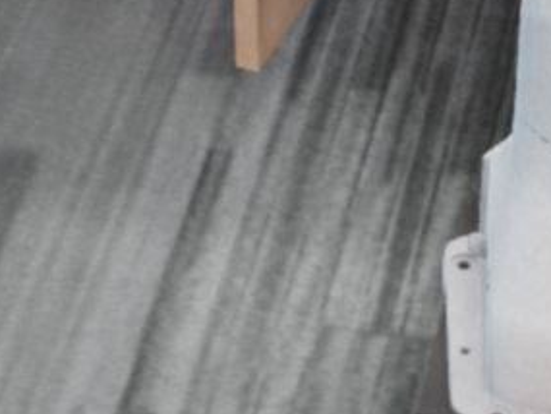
Q: Tell me how far into the scene the spot at (294, 384) sits, measured from the camera.
A) 3.23 metres
B) 6.55 metres
C) 1.59 metres
D) 13.27 metres
A: C) 1.59 metres
Q: The spot at (410, 120): less than 1 metre from camera?
A) Yes
B) No
A: B) No
Q: distance camera the spot at (89, 68)
A) 0.58 metres
B) 1.03 metres
C) 0.32 metres
D) 1.83 metres
A: D) 1.83 metres
Q: Tell me the distance between the camera and the spot at (348, 347).
A) 0.92 metres
B) 1.62 metres
A: B) 1.62 metres
Q: Distance from camera to the spot at (215, 306): does it exceed 1 metre?
A) No
B) Yes
A: B) Yes
